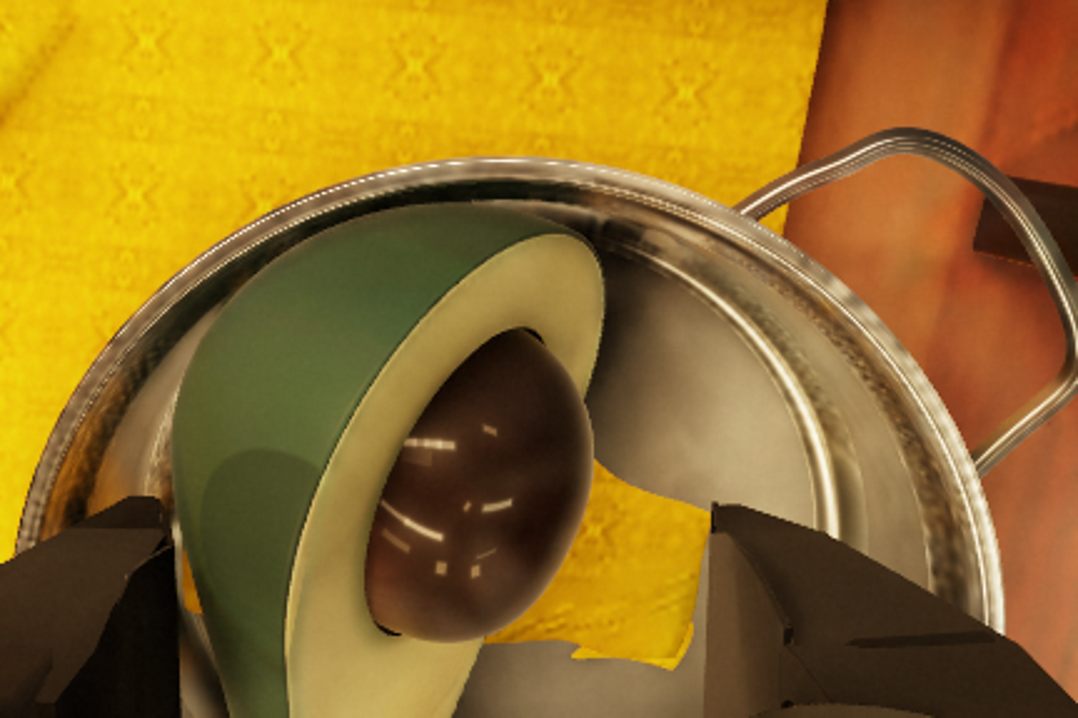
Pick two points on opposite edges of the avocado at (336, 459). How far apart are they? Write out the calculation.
Real span ≈ 3.9 cm
Endpoints: (169, 459), (593, 459)
Apparent span = 593 - 169 = 424 px
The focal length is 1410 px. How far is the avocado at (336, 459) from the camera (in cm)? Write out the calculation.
Depth = focal length * real span / apparent span = 1410 * 3.9 / 424 = 13.0 cm
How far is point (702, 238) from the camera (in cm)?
13.4
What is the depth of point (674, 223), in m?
0.134
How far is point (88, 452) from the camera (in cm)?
14.0
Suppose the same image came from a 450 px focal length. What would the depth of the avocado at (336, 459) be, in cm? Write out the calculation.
Depth = focal length * real span / apparent span = 450 * 3.9 / 424 = 4.1 cm
